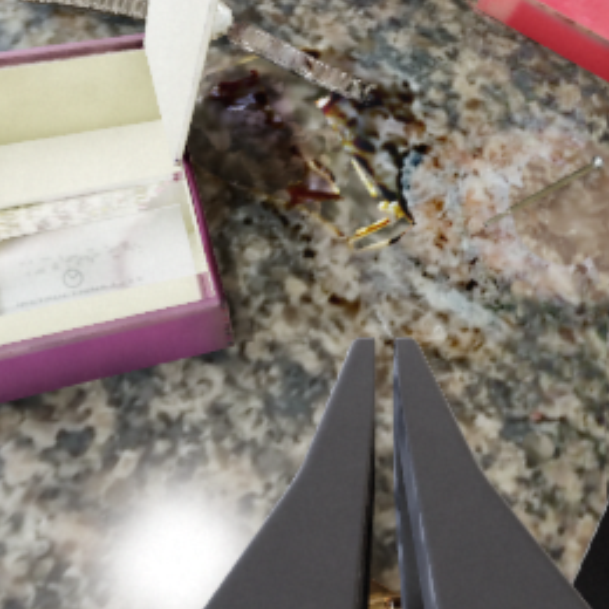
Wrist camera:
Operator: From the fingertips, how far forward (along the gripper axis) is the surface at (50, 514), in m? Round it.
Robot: Roughly 0.04 m.
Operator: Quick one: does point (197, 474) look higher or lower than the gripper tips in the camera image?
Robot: In the camera image, point (197, 474) appears lower than the gripper tips.
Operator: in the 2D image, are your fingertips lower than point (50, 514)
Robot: No.
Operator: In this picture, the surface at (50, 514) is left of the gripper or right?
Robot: Going by the photo, left.
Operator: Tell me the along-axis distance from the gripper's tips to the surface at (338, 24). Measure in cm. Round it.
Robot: 25 cm more.
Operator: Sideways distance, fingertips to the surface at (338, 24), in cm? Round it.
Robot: Estimate: 2 cm left.
